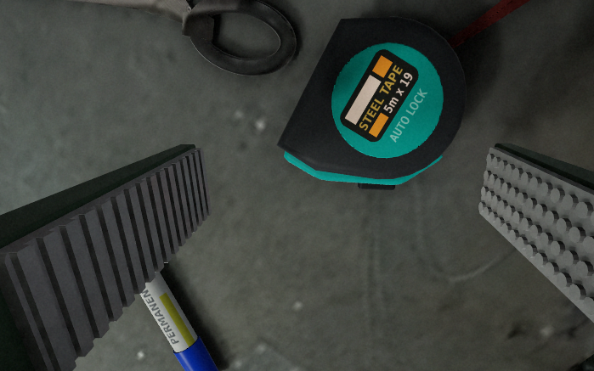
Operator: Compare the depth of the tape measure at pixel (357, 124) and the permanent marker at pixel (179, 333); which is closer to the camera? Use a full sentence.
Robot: Checking the tape measure at pixel (357, 124) against the permanent marker at pixel (179, 333), the one with less depth is the tape measure.
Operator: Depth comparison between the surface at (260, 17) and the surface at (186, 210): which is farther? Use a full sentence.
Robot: When the surface at (260, 17) and the surface at (186, 210) are compared by camera distance, the farther is the surface at (260, 17).
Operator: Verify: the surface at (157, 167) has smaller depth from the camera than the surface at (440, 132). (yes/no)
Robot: yes
